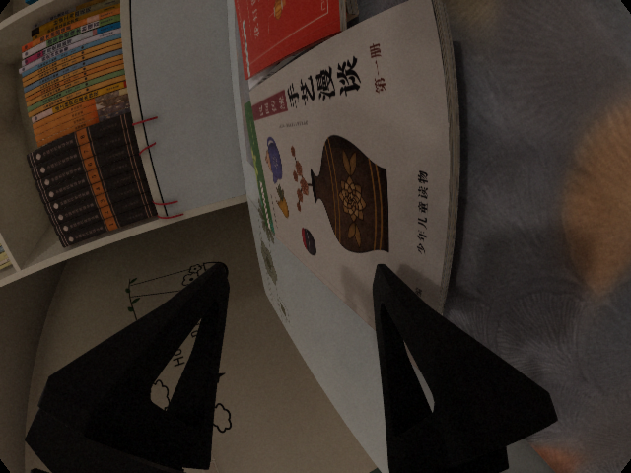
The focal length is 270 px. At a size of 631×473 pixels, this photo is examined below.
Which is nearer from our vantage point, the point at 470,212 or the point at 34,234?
the point at 470,212

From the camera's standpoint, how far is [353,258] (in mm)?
159

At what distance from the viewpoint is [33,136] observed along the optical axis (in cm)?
39.4

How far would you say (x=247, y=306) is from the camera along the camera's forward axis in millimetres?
1795

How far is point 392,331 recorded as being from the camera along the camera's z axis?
0.288 feet

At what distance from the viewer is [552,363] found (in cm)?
7.2

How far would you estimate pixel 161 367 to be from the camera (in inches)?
2.06

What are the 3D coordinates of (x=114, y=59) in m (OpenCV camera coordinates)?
(-0.367, -0.323, 0.310)

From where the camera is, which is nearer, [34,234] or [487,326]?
[487,326]

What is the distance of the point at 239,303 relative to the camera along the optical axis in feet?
5.988

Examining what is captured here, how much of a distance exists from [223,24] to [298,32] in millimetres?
349

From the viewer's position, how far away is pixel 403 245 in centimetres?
11.3

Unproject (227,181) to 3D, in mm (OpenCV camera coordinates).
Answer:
(-181, -112, 517)

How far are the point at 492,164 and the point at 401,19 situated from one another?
64 millimetres

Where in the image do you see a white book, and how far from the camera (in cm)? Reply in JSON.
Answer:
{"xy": [351, 185], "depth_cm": 13.7}

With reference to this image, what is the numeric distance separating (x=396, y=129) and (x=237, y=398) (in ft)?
5.019

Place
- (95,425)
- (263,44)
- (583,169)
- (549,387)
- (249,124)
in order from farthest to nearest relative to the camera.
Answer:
(249,124) > (263,44) > (549,387) > (583,169) > (95,425)

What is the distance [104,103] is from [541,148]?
1.925 ft

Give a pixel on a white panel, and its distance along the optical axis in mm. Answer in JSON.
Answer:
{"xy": [172, 34], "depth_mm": 319}
